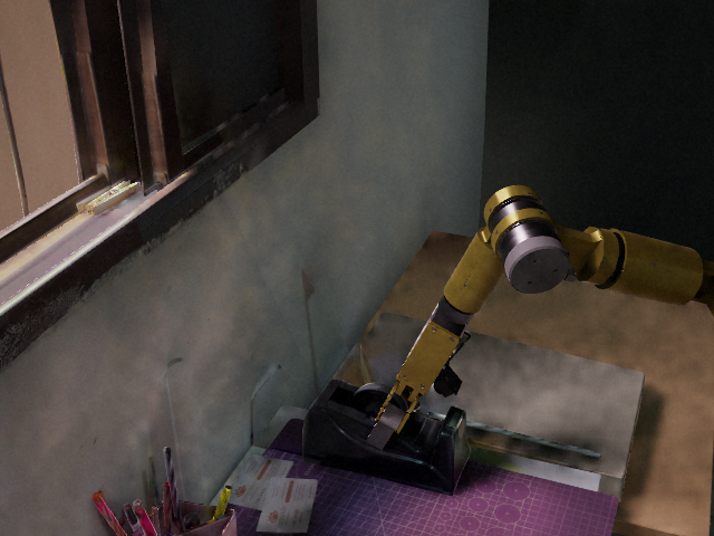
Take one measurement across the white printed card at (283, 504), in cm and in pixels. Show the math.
Physical span ≈ 6.0 cm
Edges: (264, 500), (311, 510)
Span in the image = sqrt((311 - 264)^2 + (510 - 500)^2) = 48 px
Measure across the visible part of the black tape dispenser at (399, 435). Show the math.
Physical span ≈ 21.3 cm
Edges: (306, 414), (470, 452)
Span in the image = sqrt((470 - 306)^2 + (452 - 414)^2) = 168 px
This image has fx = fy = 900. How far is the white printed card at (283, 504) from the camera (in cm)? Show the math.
Distance = focal length * physical span / span in the image = 900 * 6.0 / 48 = 112.5 cm
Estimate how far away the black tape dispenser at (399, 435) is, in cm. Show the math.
Distance = focal length * physical span / span in the image = 900 * 21.3 / 168 = 114.1 cm
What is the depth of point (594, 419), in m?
1.293
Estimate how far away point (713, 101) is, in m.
2.056
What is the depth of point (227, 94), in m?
1.060
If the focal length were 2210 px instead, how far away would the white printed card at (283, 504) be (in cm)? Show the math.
Distance = focal length * physical span / span in the image = 2210 * 6.0 / 48 = 276.2 cm
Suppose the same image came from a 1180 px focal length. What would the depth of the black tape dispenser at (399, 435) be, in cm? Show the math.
Distance = focal length * physical span / span in the image = 1180 * 21.3 / 168 = 149.6 cm
